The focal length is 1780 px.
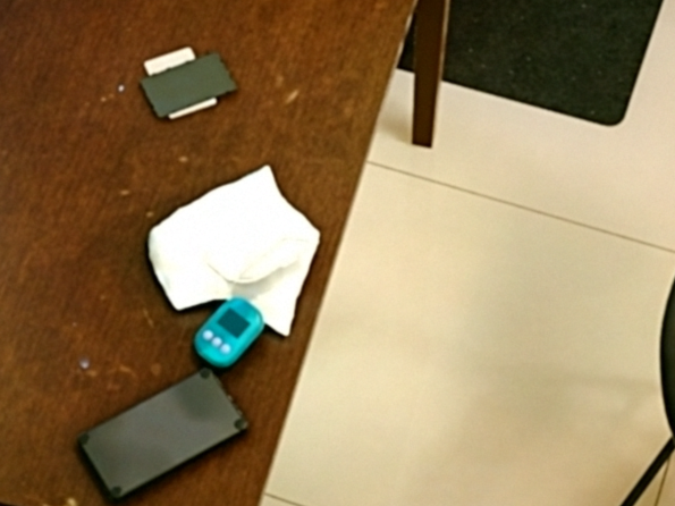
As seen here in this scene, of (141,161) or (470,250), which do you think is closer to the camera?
(141,161)

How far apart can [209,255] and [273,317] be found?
0.097 m

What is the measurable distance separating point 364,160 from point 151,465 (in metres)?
0.435

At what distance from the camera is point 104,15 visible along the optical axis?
207.6cm

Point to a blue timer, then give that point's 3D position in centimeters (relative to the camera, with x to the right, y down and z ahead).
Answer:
[241,320], at (-9.8, 6.9, 181.5)

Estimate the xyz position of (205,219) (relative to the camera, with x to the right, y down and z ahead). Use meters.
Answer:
(-0.140, -0.036, 1.887)

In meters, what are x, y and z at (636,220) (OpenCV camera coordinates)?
(0.467, -0.051, 2.810)

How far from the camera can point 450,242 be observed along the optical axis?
2787mm

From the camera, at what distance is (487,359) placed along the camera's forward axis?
2.675m

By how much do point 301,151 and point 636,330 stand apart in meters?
0.910

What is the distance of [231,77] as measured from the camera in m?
2.017

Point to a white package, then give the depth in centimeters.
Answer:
(235, 219), 188.6 centimeters

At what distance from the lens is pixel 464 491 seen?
255.8cm

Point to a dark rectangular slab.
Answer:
(211, 76)

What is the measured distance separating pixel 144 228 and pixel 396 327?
85.5 centimetres

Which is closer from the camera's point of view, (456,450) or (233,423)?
(233,423)

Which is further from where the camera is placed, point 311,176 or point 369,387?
point 369,387

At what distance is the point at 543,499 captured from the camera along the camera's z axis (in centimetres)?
255.2

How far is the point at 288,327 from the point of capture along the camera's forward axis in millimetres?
1833

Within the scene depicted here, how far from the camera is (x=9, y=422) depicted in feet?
5.863
